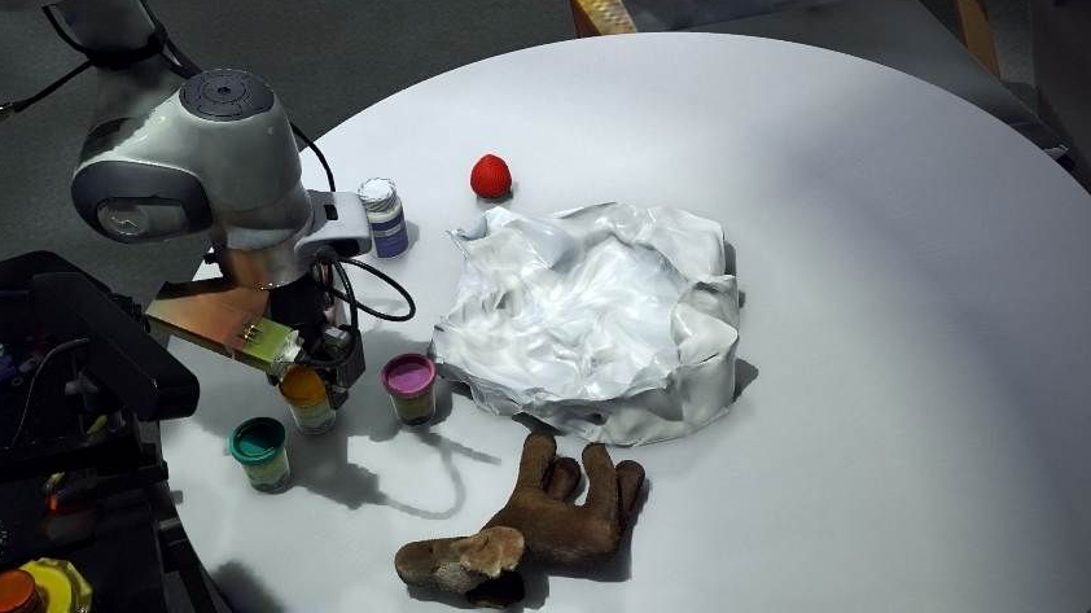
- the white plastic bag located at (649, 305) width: 0.28m
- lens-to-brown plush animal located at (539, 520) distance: 1.20m
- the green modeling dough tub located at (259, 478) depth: 1.28m
